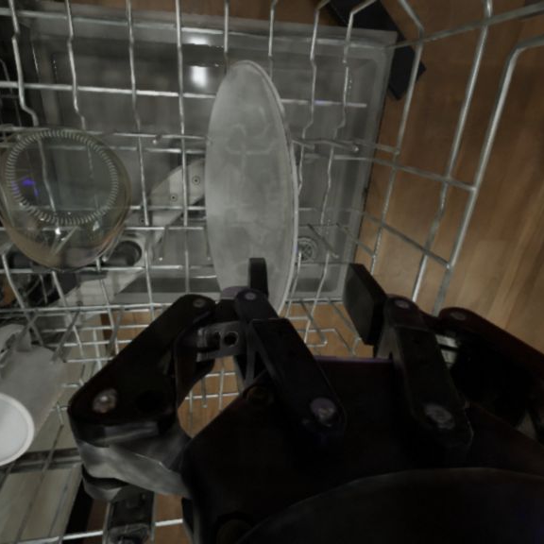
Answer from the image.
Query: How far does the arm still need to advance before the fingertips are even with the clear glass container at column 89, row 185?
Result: 2.1 in
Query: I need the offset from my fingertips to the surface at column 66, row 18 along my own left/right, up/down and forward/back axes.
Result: 6.9 in left, 5.7 in up and 7.5 in forward
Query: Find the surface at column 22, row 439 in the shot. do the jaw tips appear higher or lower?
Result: higher
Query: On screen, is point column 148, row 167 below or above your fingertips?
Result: above
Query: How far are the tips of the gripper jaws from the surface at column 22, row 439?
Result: 12.9 in
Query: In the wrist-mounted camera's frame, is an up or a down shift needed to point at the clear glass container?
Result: up
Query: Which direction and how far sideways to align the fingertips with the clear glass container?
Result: 4.8 in left
